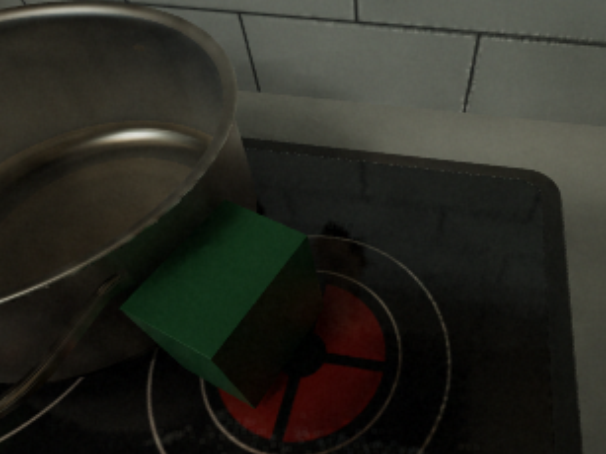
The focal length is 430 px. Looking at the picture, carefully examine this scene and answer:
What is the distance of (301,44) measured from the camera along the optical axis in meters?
0.198

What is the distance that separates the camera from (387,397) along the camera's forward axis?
0.383 feet

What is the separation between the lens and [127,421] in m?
0.127

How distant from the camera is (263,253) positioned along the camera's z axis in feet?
0.357

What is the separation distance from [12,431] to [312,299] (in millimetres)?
90

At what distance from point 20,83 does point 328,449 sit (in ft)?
0.548

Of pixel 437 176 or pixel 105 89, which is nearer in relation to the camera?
pixel 437 176

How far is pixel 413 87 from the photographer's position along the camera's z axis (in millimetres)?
195

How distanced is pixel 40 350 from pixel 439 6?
0.169 m

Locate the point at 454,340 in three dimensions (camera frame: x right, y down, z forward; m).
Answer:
(0.047, 0.035, 0.124)

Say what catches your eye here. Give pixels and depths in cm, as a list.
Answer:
- green block [253,312]: 10.1 cm

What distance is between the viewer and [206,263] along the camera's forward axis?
11.0cm

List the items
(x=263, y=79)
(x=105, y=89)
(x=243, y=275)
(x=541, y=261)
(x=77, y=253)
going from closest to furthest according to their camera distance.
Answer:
(x=243, y=275) < (x=541, y=261) < (x=77, y=253) < (x=105, y=89) < (x=263, y=79)

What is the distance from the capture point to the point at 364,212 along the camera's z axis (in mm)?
162

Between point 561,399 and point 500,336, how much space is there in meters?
0.025

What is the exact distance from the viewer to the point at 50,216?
0.182 metres

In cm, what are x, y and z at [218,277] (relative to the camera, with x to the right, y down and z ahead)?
(-1.9, 1.3, 10.6)
